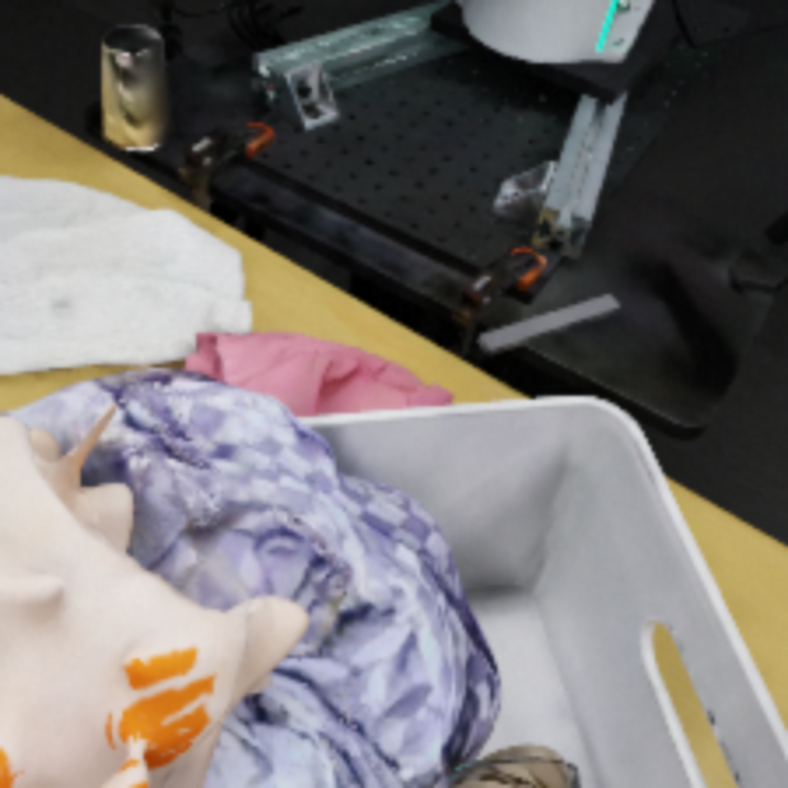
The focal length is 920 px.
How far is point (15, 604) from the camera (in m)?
0.283
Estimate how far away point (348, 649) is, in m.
0.377
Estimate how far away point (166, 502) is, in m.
0.383
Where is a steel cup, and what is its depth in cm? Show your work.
Position in the image: (124, 99)
Opposite edges: (138, 25), (138, 150)
Apparent span = 150 - 25 = 125 px
Real span ≈ 10.4 cm
Depth = focal length * real span / apparent span = 920 * 10.4 / 125 = 76.5 cm
